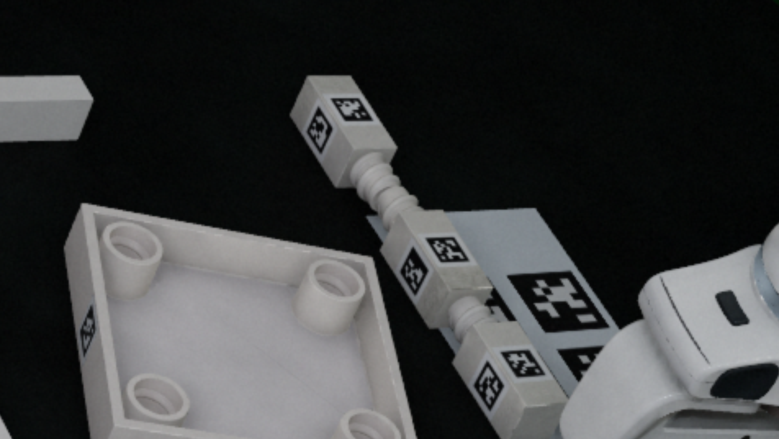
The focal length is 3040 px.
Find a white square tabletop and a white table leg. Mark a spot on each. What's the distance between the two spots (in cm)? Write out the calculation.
White square tabletop: pixel (310, 405), depth ~ 155.7 cm
White table leg: pixel (442, 279), depth ~ 163.9 cm
Gap in the image plane ~ 9.6 cm
Depth gap = 163.9 - 155.7 = 8.2 cm
Distance = sqrt(gap in the image plane**2 + depth gap**2) = sqrt(9.6**2 + 8.2**2) = 12.6 cm
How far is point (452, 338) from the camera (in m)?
1.654
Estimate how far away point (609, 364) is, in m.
1.426
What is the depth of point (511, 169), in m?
1.794
